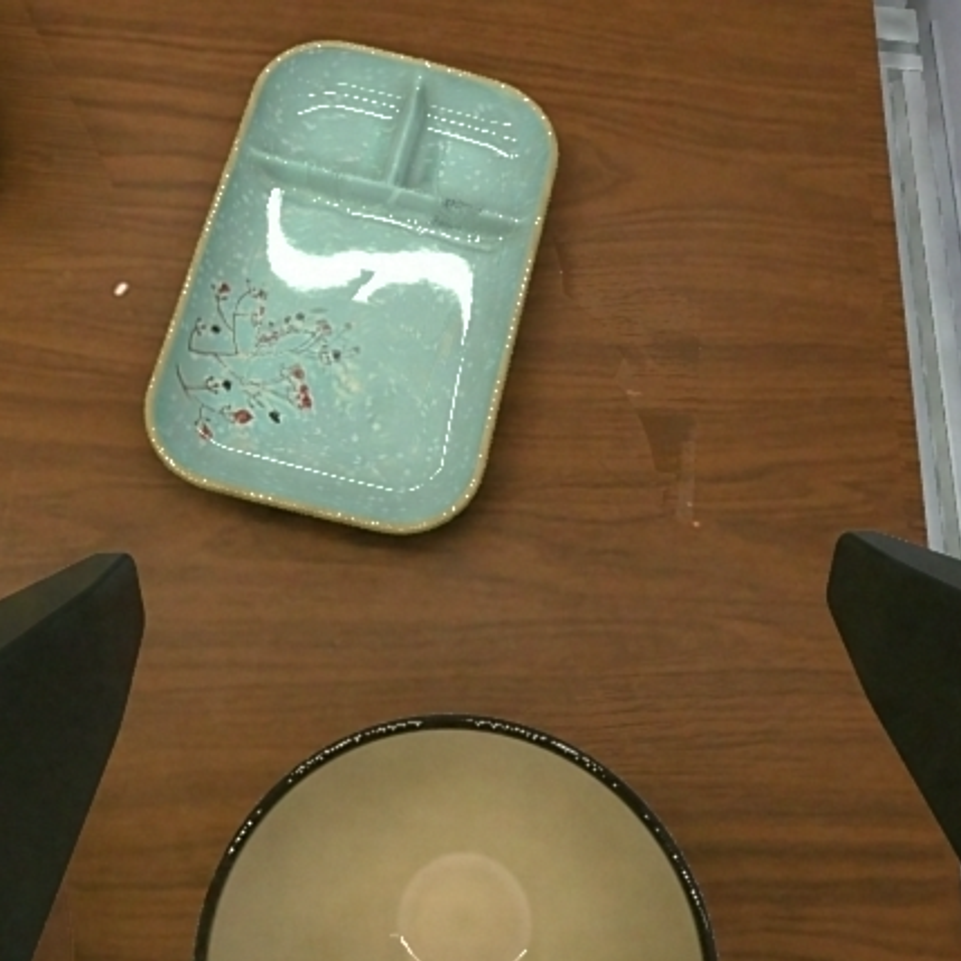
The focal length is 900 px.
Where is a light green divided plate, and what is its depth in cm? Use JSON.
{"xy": [352, 220], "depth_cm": 39.7}
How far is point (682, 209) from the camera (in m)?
0.42
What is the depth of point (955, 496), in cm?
41.5
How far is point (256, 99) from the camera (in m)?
0.39
